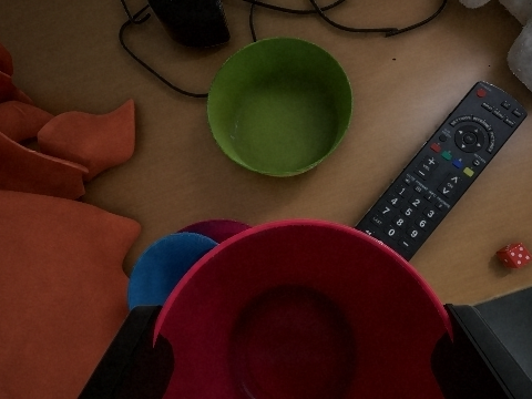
Q1. How far is the black cable located at (390, 33) from the fingertips, broken down into sideways, up-down and forward-back?
A1. right 9.7 cm, up 8.8 cm and forward 27.6 cm

Q2. what's the forward distance to the black remote control from the fingertips along the gripper's pointing direction
A2. ~18.2 cm

Q3. Does the end effector need a leftward or rightward shift to align with the black remote control?
A3. right

Q4. whats the distance gripper tips -> the green bowl located at (293, 103)
A4. ~25.0 cm

